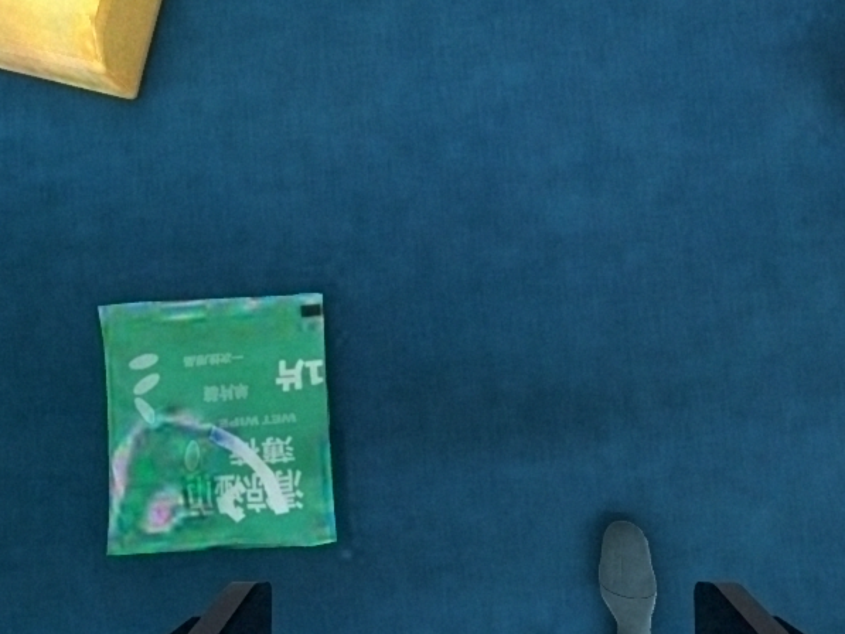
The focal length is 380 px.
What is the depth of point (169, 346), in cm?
15.2
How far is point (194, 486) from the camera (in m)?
0.15
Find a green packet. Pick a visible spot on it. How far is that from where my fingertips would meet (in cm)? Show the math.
Where the fingertips would meet: pixel (481, 603), depth ≈ 8.3 cm
Green packet: pixel (238, 402), depth ≈ 15.0 cm
Ahead = object depth − fingertip depth = 15.0 − 8.3 = 6.7 cm
Right of the fingertips ≈ -9.2 cm
Down from the fingertips ≈ -2.2 cm
Total distance = √(ahead² + right² + down²) = √(6.7² + (-9.2)² + (-2.2)²) = 11.6 cm
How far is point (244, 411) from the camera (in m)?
0.15
